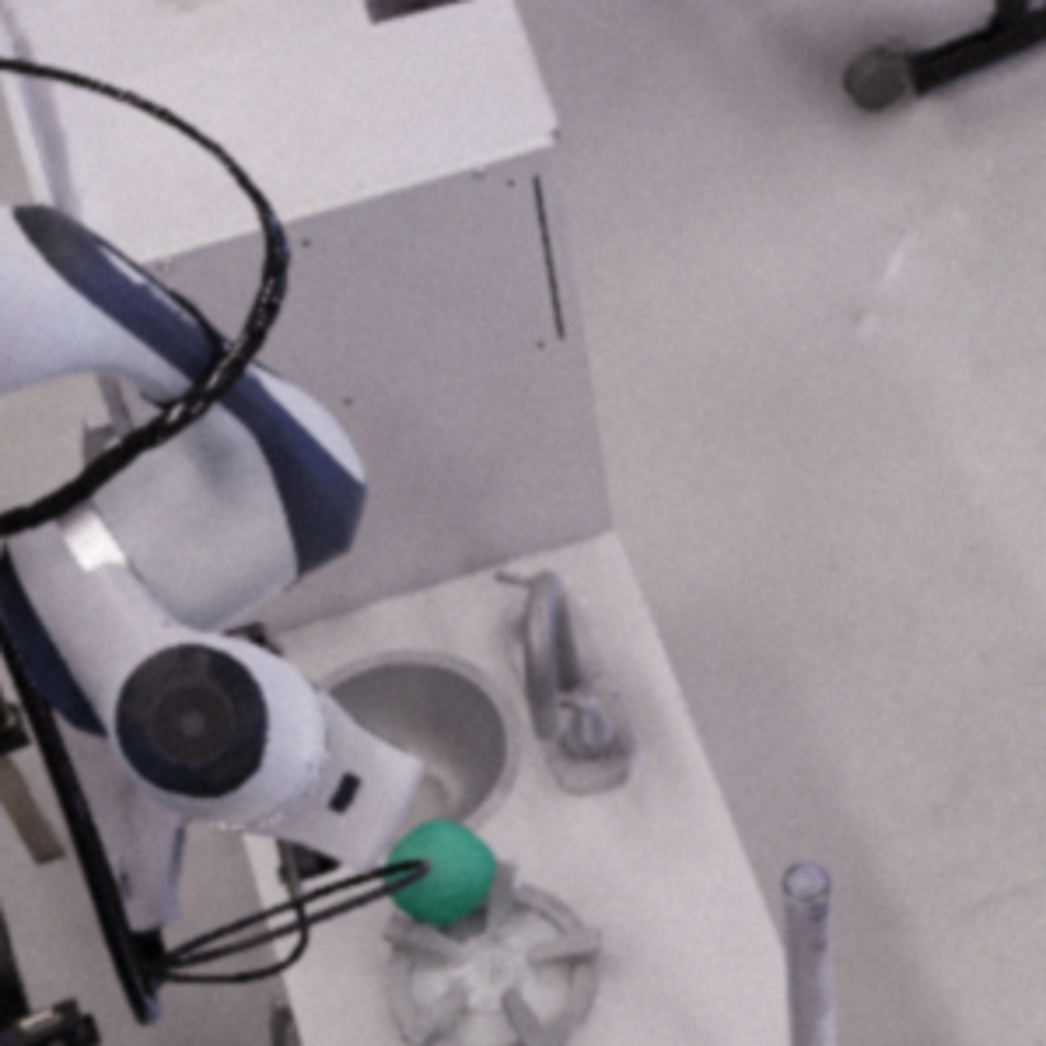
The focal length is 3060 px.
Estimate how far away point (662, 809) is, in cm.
197.6
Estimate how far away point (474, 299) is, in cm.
188.4
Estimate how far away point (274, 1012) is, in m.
2.052
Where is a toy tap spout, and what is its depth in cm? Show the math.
Position in the image: (540, 655)
Edges: (554, 574), (554, 741)
Span in pixels = 741 - 574 = 167 px
Real span: about 10.4 cm
Distance from the camera = focal length * real span / span in pixels = 3060 * 10.4 / 167 = 190.6 cm
